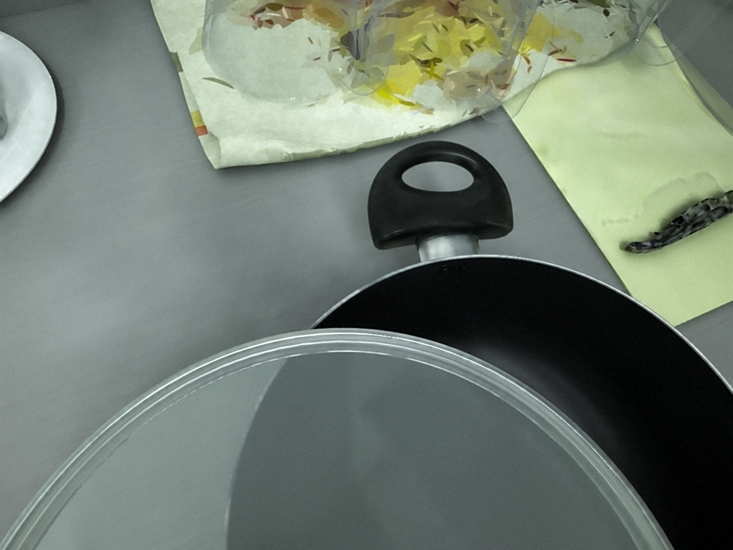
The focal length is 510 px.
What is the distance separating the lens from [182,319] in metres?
0.34

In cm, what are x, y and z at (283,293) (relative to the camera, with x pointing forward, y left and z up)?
(35.6, 5.9, -1.3)

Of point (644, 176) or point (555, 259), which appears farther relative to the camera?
point (644, 176)

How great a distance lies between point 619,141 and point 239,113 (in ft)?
1.07

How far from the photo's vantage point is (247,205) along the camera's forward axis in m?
0.39

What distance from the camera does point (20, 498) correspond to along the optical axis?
0.29 metres

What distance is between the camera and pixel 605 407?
0.32 meters

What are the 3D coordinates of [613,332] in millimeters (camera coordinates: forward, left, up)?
(282, -137, -32)

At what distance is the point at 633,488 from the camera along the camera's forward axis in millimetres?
188

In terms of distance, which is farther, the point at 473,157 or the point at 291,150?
the point at 291,150

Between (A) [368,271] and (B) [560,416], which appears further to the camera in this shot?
(A) [368,271]

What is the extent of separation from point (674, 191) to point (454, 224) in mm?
266

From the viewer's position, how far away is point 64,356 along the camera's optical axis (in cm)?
32.4

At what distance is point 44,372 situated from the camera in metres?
0.32

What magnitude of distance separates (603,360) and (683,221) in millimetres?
166

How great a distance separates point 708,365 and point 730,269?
0.20m

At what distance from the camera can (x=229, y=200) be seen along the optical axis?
1.265ft
